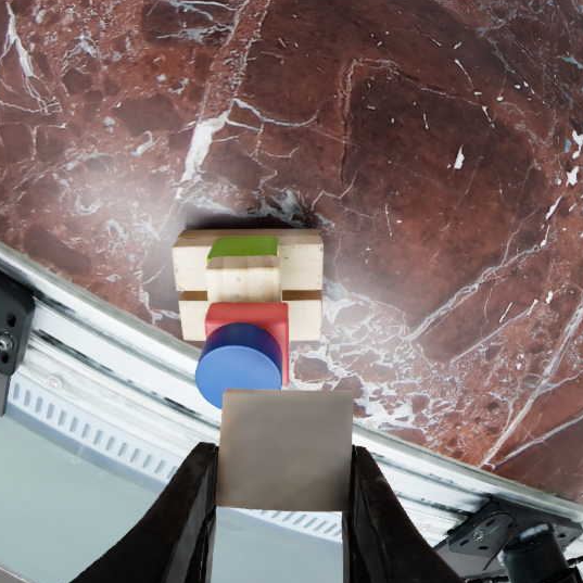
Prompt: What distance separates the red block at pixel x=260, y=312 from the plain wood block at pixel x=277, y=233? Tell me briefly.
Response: Looks like 7 cm.

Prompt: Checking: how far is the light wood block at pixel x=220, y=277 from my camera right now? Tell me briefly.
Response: About 15 cm.

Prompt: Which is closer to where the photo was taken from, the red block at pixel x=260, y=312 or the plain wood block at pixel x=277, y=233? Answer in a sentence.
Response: That would be the red block.

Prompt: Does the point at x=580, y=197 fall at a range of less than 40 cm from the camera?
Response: Yes

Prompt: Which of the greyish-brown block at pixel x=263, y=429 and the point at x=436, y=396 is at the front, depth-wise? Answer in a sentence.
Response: The greyish-brown block at pixel x=263, y=429 is closer.

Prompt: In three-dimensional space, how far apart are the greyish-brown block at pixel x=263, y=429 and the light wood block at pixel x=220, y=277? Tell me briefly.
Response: ~8 cm

